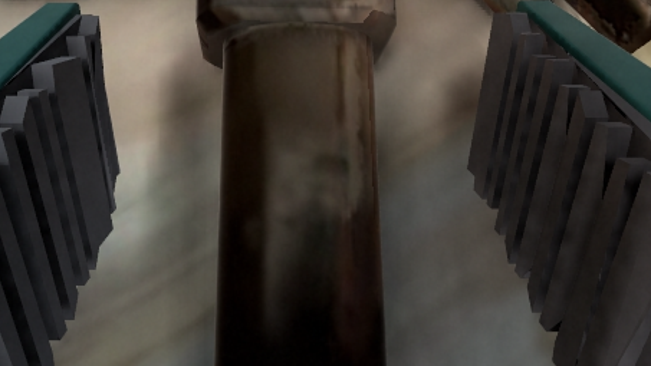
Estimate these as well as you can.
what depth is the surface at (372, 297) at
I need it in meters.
Roughly 0.096 m from the viewpoint.
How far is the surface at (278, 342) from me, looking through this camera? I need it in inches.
Depth: 3.5 in.
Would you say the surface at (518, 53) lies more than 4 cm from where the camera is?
yep
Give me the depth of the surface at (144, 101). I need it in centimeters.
That's 12.2 cm.
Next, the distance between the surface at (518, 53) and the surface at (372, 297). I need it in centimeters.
Looks like 4.3 cm.
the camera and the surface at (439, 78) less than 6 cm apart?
nope
